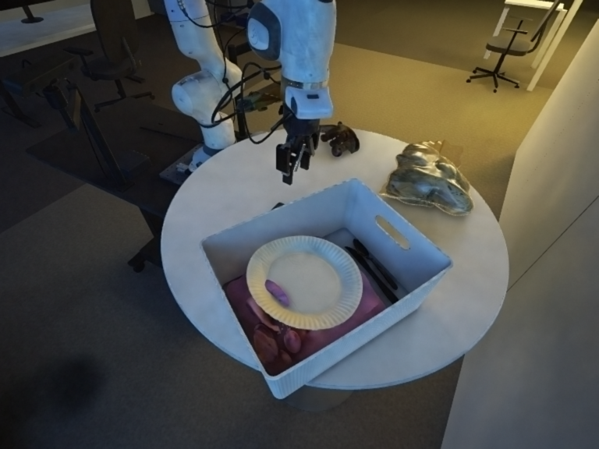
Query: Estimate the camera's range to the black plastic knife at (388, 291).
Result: 27.4 inches
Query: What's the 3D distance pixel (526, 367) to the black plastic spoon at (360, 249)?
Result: 28.8 inches
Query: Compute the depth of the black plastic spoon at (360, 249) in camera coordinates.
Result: 30.5 inches
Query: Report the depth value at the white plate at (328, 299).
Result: 22.9 inches
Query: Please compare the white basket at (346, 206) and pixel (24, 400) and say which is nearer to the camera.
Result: The white basket at (346, 206)
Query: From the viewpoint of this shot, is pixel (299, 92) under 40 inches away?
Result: Yes
